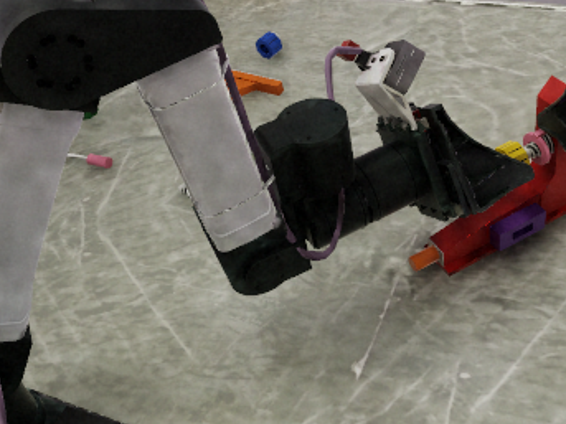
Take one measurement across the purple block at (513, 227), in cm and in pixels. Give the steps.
Physical span ~ 5.9 cm
Edge pixels: (490, 241), (545, 211)
Span in pixels = sqrt((545 - 490)**2 + (241 - 211)**2) = 63 px
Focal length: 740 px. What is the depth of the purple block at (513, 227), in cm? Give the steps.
Distance = focal length * physical span / span in pixels = 740 * 5.9 / 63 = 69.3 cm
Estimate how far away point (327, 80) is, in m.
0.594
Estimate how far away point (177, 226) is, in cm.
81.0
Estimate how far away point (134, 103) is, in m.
1.006
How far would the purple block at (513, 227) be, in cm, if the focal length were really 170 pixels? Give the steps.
Distance = focal length * physical span / span in pixels = 170 * 5.9 / 63 = 15.9 cm
